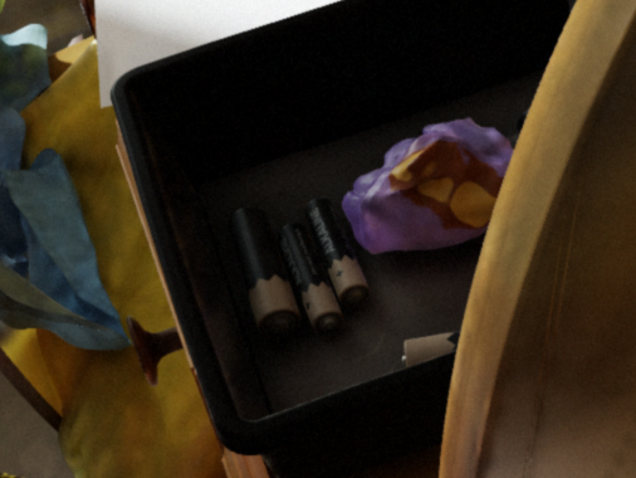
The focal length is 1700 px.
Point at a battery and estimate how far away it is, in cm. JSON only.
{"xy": [314, 211], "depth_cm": 57.1}
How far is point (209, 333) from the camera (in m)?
0.495
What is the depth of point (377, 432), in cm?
49.2
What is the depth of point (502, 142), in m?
0.556
